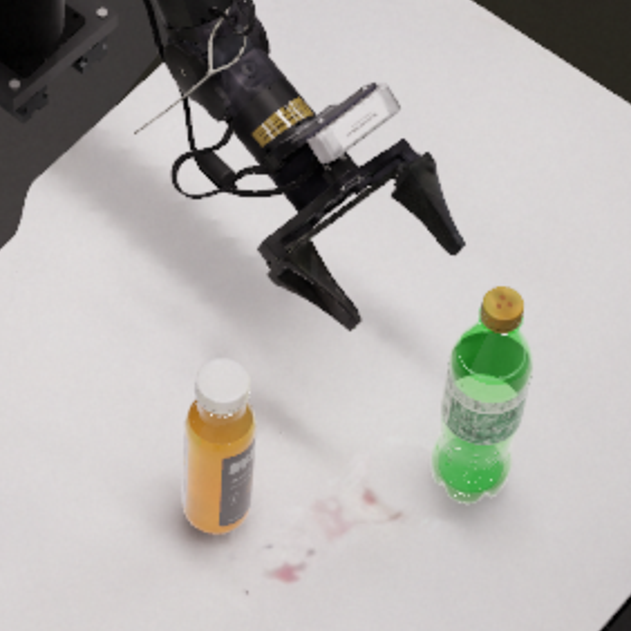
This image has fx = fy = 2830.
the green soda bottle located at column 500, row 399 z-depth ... 2.0 metres
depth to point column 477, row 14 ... 2.4 metres
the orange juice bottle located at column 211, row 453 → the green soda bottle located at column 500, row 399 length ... 0.2 metres
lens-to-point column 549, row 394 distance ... 2.2 metres
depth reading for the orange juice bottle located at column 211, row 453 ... 2.1 metres
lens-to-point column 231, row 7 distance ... 2.1 metres
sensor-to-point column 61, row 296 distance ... 2.3 metres
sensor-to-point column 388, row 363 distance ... 2.3 metres
